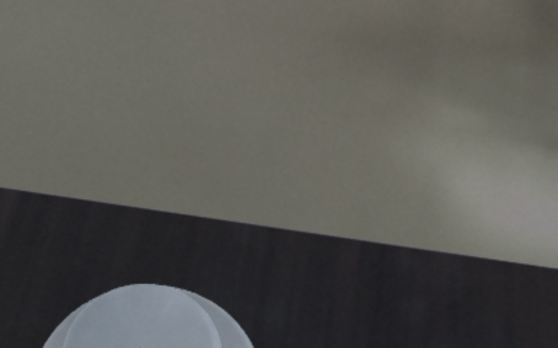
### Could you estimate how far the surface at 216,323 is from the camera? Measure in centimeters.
15.3

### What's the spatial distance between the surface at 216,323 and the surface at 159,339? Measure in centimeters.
1.8

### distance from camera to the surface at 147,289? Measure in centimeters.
14.2

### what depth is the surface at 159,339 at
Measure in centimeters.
13.6

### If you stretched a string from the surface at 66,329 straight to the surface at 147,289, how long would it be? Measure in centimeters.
2.0

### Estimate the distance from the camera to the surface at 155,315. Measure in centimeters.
13.9

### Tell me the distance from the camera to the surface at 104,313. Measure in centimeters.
13.8

